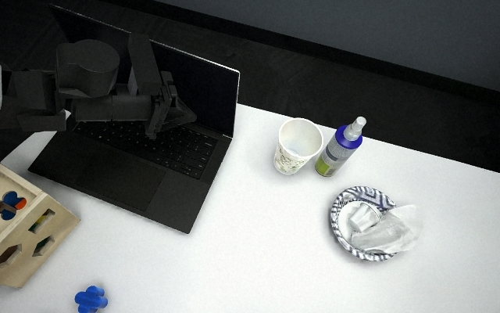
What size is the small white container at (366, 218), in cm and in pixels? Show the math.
Real span ≈ 5.7 cm
Edge pixels: (353, 229), (373, 209)
Span in the image = √((373 − 353)² + (229 − 209)²) = 28 px
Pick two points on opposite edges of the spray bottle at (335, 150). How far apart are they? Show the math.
Real span ≈ 4.9 cm
Edge pixels: (327, 144), (347, 159)
Span in the image = √((347 − 327)² + (159 − 144)²) = 25 px
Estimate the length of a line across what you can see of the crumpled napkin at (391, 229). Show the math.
Real span ≈ 14.3 cm
Edge pixels: (351, 237), (423, 224)
Span in the image = √((423 − 351)² + (237 − 224)²) = 73 px
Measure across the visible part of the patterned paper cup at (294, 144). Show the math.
Real span ≈ 8.1 cm
Edge pixels: (279, 130), (309, 159)
Span in the image = √((309 − 279)² + (159 − 130)²) = 42 px
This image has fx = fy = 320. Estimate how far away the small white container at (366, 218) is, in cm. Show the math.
Depth = focal length × real span / span in the image = 320 × 5.7 / 28 = 65.1 cm
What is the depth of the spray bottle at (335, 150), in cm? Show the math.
Depth = focal length × real span / span in the image = 320 × 4.9 / 25 = 62.7 cm
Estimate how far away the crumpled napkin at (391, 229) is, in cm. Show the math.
Depth = focal length × real span / span in the image = 320 × 14.3 / 73 = 62.7 cm
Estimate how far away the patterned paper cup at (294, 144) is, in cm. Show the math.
Depth = focal length × real span / span in the image = 320 × 8.1 / 42 = 61.7 cm
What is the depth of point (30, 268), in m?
0.540
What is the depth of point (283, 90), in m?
1.701
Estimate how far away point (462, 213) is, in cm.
70.7
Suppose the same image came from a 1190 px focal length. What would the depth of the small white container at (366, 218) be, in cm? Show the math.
Depth = focal length × real span / span in the image = 1190 × 5.7 / 28 = 242.2 cm
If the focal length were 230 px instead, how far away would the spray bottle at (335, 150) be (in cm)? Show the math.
Depth = focal length × real span / span in the image = 230 × 4.9 / 25 = 45.1 cm
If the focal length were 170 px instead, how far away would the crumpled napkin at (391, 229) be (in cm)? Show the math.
Depth = focal length × real span / span in the image = 170 × 14.3 / 73 = 33.3 cm
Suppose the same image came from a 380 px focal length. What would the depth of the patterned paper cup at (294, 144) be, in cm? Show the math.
Depth = focal length × real span / span in the image = 380 × 8.1 / 42 = 73.3 cm
